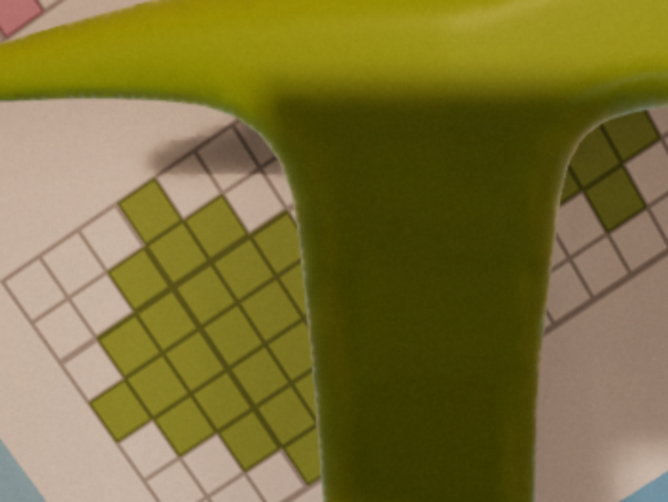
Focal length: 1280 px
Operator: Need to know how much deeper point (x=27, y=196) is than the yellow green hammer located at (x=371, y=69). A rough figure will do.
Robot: About 0.07 m.
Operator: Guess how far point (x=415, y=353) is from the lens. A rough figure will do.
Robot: About 0.10 m.
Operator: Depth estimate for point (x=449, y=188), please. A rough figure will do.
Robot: About 0.10 m.
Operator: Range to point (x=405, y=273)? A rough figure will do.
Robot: About 0.10 m.
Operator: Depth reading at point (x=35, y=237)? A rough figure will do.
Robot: About 0.17 m.
